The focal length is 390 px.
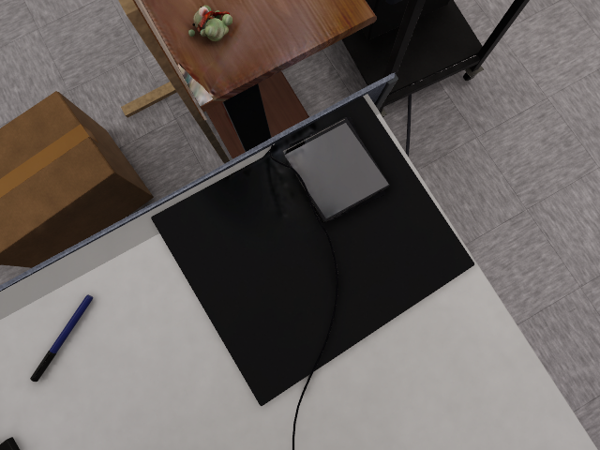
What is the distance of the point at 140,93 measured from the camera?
4.712ft

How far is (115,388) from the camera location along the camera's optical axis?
1.864 ft

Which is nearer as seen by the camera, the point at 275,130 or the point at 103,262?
the point at 103,262

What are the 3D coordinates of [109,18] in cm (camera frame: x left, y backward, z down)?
(73.5, -149.5, -79.6)

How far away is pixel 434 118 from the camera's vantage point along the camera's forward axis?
138.9cm

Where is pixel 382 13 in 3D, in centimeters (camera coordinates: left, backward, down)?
(-25.0, -117.0, -63.7)

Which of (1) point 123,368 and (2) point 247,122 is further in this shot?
(2) point 247,122

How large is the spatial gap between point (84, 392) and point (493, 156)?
135.8cm

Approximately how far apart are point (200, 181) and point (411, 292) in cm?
36.8

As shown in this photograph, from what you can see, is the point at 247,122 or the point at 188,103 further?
the point at 247,122

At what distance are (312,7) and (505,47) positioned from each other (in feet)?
3.57

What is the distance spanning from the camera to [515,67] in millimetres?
1415

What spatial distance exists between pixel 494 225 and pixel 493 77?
0.55 m

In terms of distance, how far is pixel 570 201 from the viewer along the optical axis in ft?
4.34

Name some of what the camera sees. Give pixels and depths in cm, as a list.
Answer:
- pen (58,341): 57.1 cm
- grey rectangular box (335,174): 59.7 cm
- green plush toy (202,18): 64.2 cm
- desk mat (286,278): 58.7 cm

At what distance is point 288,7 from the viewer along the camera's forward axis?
68.0 cm

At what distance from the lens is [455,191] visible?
1.34 metres

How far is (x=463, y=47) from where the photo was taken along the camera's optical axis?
49.74 inches
